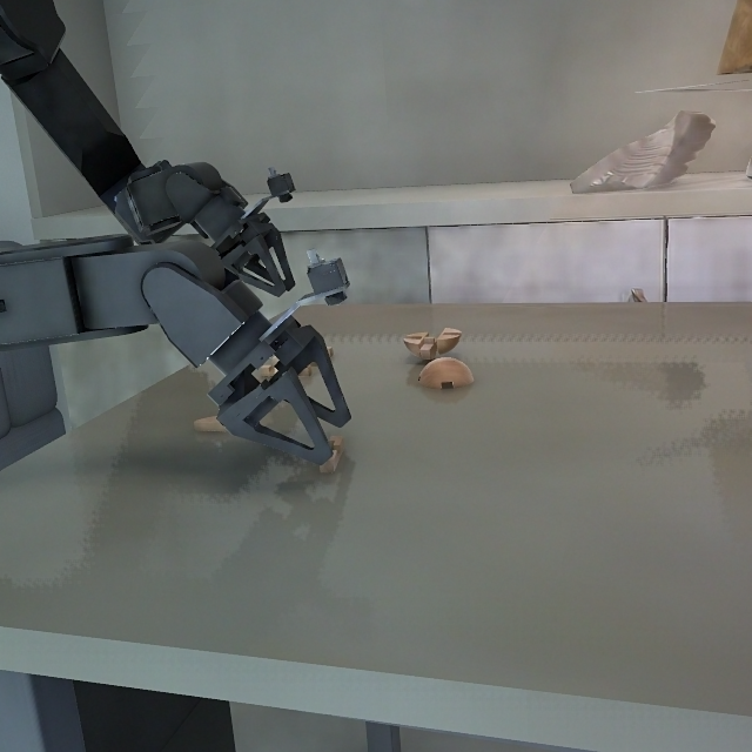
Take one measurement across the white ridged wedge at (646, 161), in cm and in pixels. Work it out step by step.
True size: about 8.1 cm
Opposite edges: (634, 142), (661, 185)
Size in the image = sqrt((661 - 634)^2 + (185 - 142)^2) = 51 px
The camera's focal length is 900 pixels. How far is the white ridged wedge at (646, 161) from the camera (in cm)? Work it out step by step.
Depth = focal length * true size / size in the image = 900 * 8.1 / 51 = 142.9 cm
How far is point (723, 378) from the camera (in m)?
0.887
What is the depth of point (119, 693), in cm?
136.6
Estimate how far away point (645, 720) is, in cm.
42.3
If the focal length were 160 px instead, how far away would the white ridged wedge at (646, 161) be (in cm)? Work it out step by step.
Depth = focal length * true size / size in the image = 160 * 8.1 / 51 = 25.4 cm
